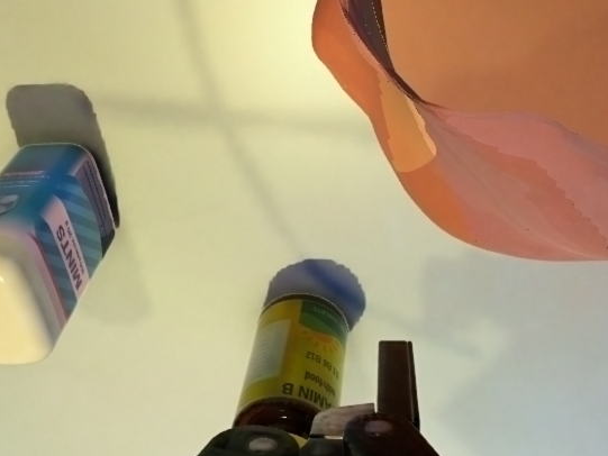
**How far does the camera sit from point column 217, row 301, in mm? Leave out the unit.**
413

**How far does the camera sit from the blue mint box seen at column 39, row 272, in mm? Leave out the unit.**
308

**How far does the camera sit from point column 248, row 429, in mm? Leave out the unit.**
119

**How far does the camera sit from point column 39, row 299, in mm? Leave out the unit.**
307

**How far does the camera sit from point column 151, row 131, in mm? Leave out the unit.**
358

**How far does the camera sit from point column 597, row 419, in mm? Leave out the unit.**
430

